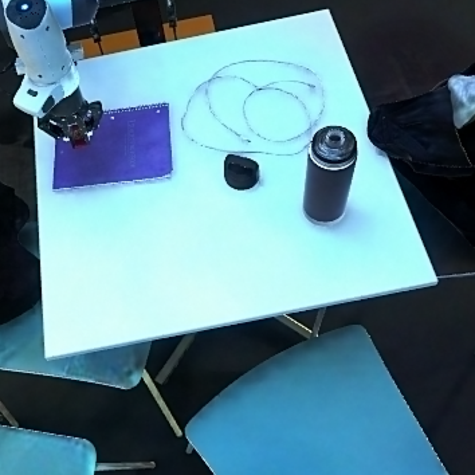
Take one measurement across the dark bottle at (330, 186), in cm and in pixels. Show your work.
Physical size ≈ 8.4 cm
Edge pixels: (304, 183), (350, 189)
Size in the image = √((350 - 304)² + (189 - 183)²) = 46 px
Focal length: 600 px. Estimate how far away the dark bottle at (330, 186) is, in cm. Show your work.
Depth = focal length · physical size / size in the image = 600 · 8.4 / 46 = 109.6 cm
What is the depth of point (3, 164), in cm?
232.1
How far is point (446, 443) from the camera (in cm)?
167.3
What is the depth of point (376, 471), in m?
1.238
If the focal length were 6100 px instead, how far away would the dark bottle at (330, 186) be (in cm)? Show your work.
Depth = focal length · physical size / size in the image = 6100 · 8.4 / 46 = 1113.9 cm
